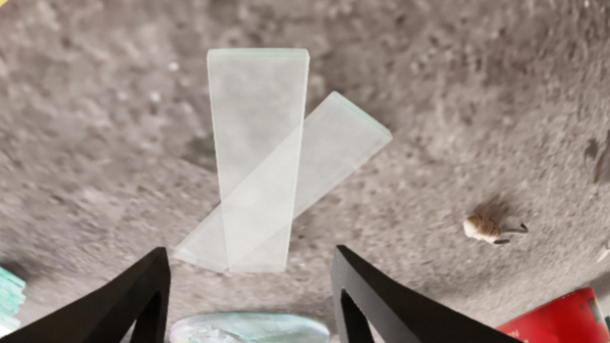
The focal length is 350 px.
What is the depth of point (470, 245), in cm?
18.4
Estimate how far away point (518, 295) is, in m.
0.262
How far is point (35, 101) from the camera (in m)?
0.113
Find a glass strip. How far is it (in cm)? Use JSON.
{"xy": [267, 115], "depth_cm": 10.6}
